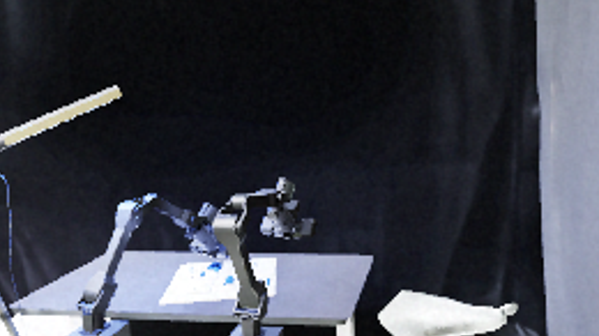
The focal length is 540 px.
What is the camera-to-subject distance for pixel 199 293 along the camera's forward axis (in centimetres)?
194.0

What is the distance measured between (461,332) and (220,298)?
91.3 centimetres

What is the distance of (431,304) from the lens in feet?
7.21

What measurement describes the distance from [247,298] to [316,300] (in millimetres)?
333

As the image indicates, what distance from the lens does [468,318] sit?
2.07m

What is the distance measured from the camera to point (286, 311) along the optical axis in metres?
1.76

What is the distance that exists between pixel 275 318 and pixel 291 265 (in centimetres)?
45.6

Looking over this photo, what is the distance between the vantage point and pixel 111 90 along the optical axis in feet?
6.04

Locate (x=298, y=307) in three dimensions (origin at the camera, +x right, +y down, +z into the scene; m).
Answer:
(0.005, 0.449, 1.784)

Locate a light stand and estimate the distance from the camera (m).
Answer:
(12, 136), 1.745 m

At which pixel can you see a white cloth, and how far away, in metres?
[408,307], 2.179 metres

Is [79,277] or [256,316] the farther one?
[79,277]

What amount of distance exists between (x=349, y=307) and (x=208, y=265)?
68.5cm

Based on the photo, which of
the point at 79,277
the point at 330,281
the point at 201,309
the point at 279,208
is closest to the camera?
the point at 279,208

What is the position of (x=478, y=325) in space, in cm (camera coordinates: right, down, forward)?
(68.8, 60.2, 205.7)

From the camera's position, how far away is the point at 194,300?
189.4cm

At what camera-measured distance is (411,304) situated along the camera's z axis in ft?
7.24

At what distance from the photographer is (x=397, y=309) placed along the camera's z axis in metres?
2.16

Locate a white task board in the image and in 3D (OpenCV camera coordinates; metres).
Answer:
(187, 291), at (-0.379, 0.428, 1.954)

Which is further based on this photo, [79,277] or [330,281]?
[79,277]
